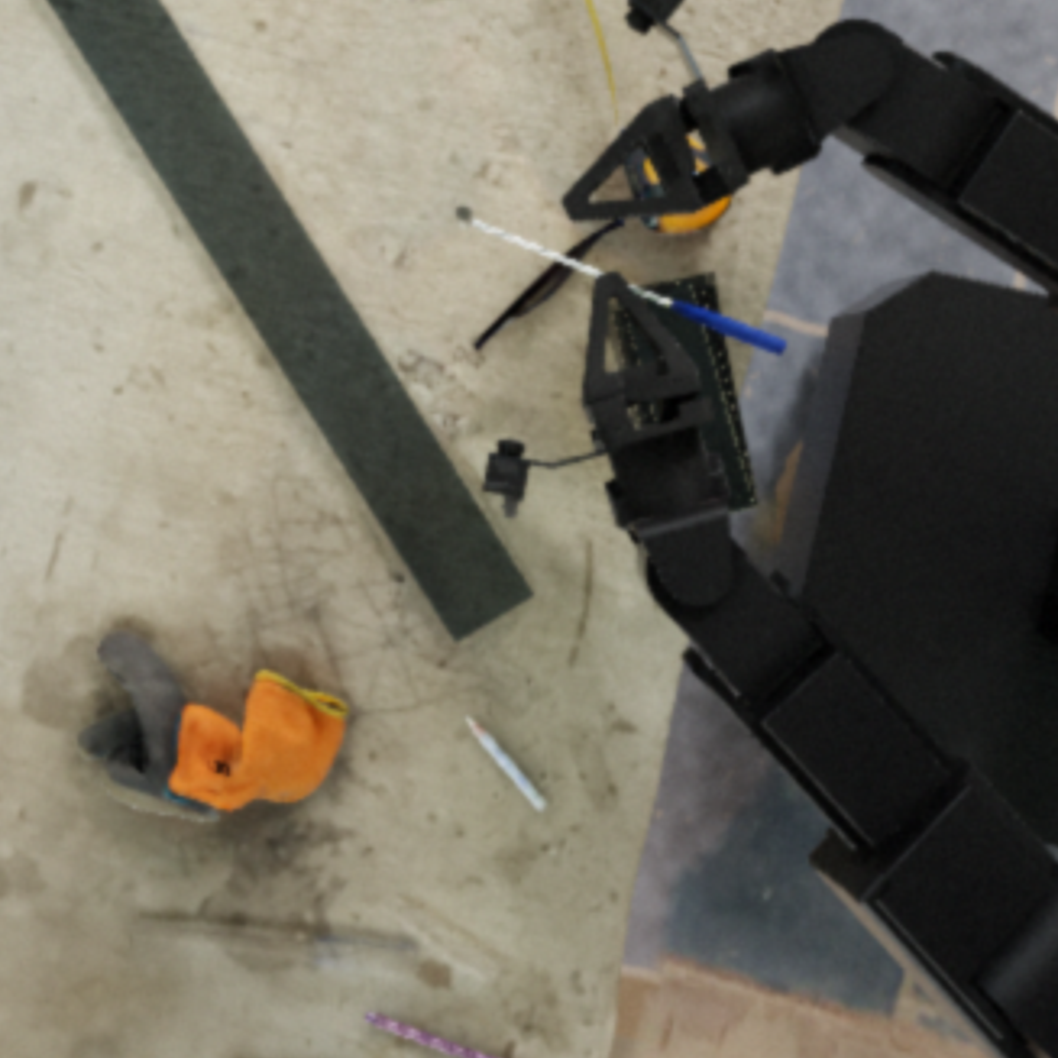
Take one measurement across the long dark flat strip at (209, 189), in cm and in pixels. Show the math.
Real size ~ 6.8 cm
Edge pixels: (178, 209), (259, 158)
Size in the image = sqrt((259 - 178)**2 + (209 - 158)**2) = 96 px
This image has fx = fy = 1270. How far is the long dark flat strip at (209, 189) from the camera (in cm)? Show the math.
Distance = focal length * real size / size in the image = 1270 * 6.8 / 96 = 90.0 cm
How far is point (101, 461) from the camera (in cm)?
91.2
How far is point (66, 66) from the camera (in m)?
0.912
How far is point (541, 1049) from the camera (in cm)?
89.5
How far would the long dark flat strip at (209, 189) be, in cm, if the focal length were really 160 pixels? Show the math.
Distance = focal length * real size / size in the image = 160 * 6.8 / 96 = 11.3 cm
